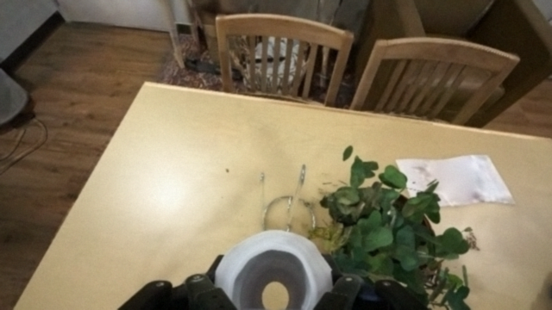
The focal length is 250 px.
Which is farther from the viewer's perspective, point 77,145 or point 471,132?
point 77,145

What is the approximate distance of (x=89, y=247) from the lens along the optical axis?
1.832 ft

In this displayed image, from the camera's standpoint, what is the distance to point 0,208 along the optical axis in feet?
4.305

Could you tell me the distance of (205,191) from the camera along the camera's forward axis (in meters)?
0.636

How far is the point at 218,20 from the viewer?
841 millimetres

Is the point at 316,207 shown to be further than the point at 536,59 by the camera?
No

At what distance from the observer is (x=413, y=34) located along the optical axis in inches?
45.12

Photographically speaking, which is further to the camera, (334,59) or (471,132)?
(334,59)

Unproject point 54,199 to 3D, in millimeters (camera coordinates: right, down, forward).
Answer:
(-1205, 242, 1349)

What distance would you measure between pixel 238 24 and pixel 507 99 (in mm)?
1512

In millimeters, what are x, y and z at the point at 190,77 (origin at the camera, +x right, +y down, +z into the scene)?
(-629, -566, 1816)

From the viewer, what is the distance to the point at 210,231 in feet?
1.926

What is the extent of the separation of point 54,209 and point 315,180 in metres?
1.461

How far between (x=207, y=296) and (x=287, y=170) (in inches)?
22.31

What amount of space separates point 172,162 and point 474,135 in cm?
89.9

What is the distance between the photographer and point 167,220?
0.596 meters

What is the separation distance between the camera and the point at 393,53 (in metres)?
0.835
